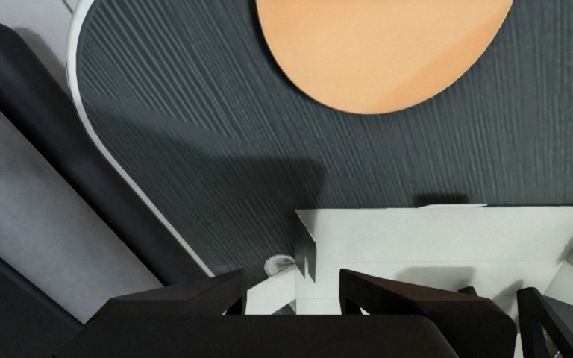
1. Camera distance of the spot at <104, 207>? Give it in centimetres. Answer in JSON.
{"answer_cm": 34.2}
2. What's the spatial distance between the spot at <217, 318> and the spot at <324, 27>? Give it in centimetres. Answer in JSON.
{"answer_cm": 10.1}
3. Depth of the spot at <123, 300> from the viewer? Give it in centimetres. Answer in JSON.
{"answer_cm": 6.7}
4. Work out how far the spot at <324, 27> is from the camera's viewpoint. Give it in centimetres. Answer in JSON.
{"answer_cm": 11.4}
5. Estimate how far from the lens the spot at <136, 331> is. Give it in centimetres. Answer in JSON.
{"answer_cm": 5.9}
